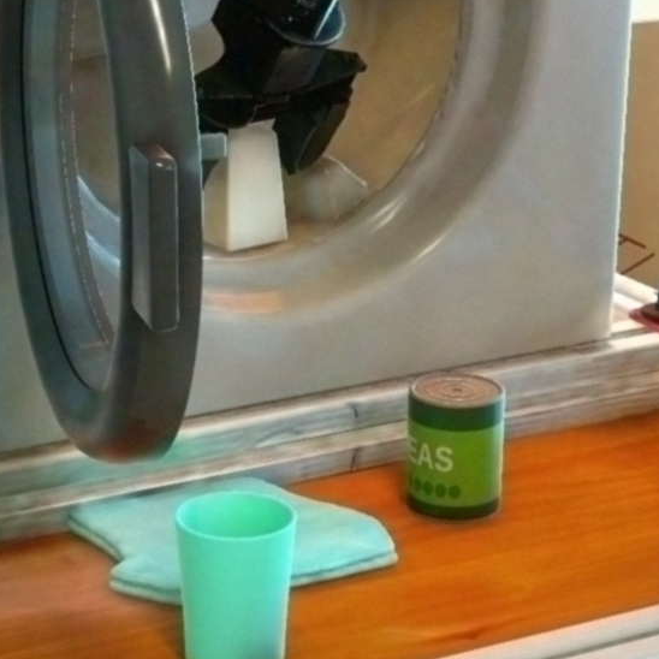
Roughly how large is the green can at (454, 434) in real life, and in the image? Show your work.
Physical span ≈ 7.3 cm
Edge pixels: (453, 524), (456, 372)
Span in pixels = √((456 − 453)² + (524 − 372)²) = 152 px
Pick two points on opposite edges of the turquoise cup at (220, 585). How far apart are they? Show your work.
Physical span ≈ 4.4 cm
Edge pixels: (180, 585), (289, 585)
Span in pixels = 289 − 180 = 109 px
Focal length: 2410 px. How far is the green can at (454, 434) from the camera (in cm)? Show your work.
Distance from the camera = focal length × physical span / span in pixels = 2410 × 7.3 / 152 = 115.7 cm
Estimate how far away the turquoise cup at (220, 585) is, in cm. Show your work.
Distance from the camera = focal length × physical span / span in pixels = 2410 × 4.4 / 109 = 97.3 cm
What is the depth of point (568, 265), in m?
1.222
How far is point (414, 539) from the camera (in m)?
1.107
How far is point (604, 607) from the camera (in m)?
1.038
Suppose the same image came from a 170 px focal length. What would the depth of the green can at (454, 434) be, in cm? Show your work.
Distance from the camera = focal length × physical span / span in pixels = 170 × 7.3 / 152 = 8.2 cm
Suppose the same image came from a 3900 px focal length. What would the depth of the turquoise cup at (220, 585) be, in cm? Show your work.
Distance from the camera = focal length × physical span / span in pixels = 3900 × 4.4 / 109 = 157.4 cm
